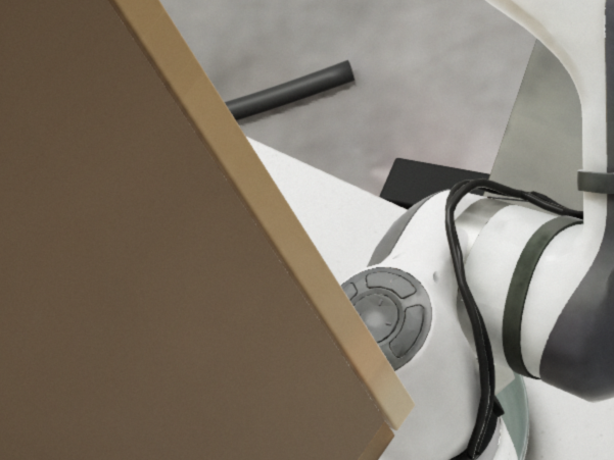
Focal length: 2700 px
Input: Looking at this photo, what's the depth of the spot at pixel (x=351, y=116)? No need to be exact.
Output: About 3.3 m.
Input: What distance separates the spot at pixel (x=509, y=402) from the camera? No need to be exact.
Output: About 2.0 m.
Input: distance from the spot at pixel (x=351, y=116) to the spot at pixel (x=610, y=96)? No need to be exact.
Output: About 1.8 m.
Input: how far the spot at pixel (x=151, y=417) from the spot at pixel (x=398, y=411)
No need to be exact.
Output: About 0.2 m.
Input: Give me the range from the camera to the spot at pixel (x=610, y=96). No need to be exact.
Output: About 1.5 m.
Input: Check whether the distance from the camera to the spot at pixel (x=151, y=417) exceeds 0.9 m. (yes/no)
Output: Yes.
